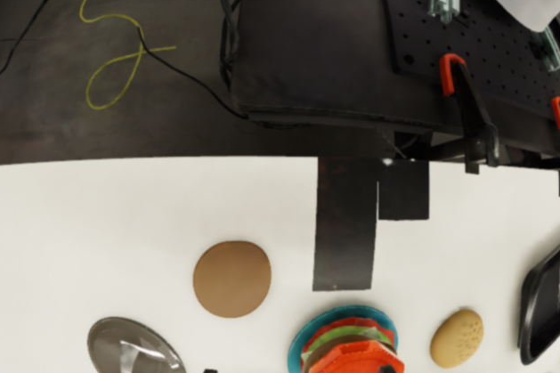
Along the hand's own axes, what displacement gets it to the burger tomato in inches?
=> 1.9 inches right, 0.2 inches up and 2.1 inches forward.
The round lid @ (135, 359) closer than 3 inches to the fingertips? Write 1 for yes and 0 for no.
=> 0
how far till the fingertips are even with the black grill pan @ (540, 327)
[inches]
=> 3.3 inches.
Is the gripper more to the left than the brown disc is? Write 1 for yes and 0 for no.
=> 0
